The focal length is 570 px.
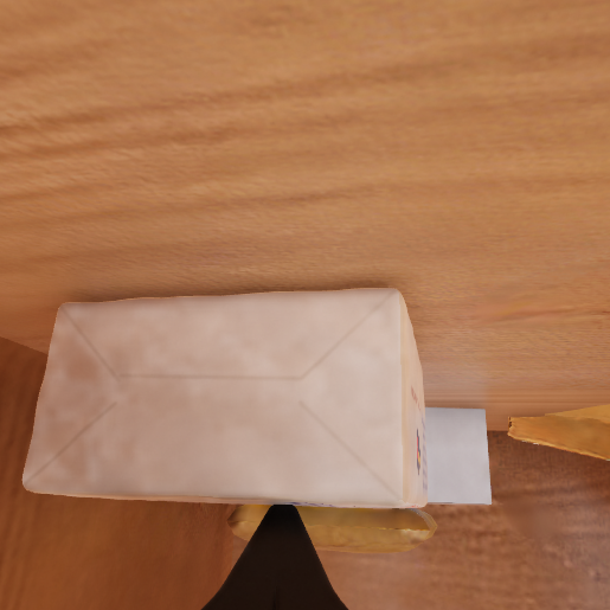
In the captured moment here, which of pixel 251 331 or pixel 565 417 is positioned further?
pixel 565 417

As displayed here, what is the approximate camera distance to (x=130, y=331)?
4.35 inches

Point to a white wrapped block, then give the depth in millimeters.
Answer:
(230, 428), 99 millimeters

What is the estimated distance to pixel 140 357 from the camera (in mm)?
108

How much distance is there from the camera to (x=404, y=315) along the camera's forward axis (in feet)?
0.331

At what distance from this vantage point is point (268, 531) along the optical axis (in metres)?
0.095

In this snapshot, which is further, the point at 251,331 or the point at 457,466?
the point at 457,466

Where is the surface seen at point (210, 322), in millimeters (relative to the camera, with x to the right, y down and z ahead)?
(-18, 3, 107)

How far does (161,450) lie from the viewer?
0.101 m

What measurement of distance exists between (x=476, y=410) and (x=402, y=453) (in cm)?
13.9

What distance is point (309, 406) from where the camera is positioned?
97 millimetres

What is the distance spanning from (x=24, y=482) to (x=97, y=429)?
0.017m

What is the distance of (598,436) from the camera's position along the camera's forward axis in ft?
0.728

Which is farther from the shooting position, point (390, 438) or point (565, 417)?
point (565, 417)

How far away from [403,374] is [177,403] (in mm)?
40

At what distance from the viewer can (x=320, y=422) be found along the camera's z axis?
9.6cm

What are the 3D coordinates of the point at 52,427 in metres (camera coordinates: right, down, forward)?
(-0.047, 0.023, 0.108)
